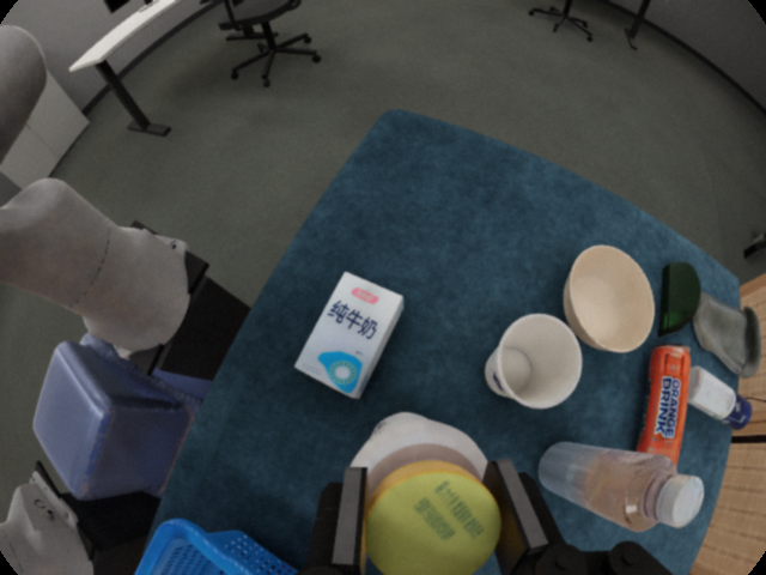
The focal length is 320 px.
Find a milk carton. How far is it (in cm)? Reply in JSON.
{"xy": [334, 355], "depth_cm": 28.7}
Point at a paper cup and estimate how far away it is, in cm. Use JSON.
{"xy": [541, 358], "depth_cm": 28.7}
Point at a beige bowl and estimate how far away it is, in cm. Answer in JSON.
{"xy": [600, 312], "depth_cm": 32.0}
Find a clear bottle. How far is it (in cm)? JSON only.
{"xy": [615, 491], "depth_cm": 14.2}
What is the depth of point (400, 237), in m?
0.374
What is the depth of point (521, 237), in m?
0.365
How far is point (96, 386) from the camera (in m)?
0.308
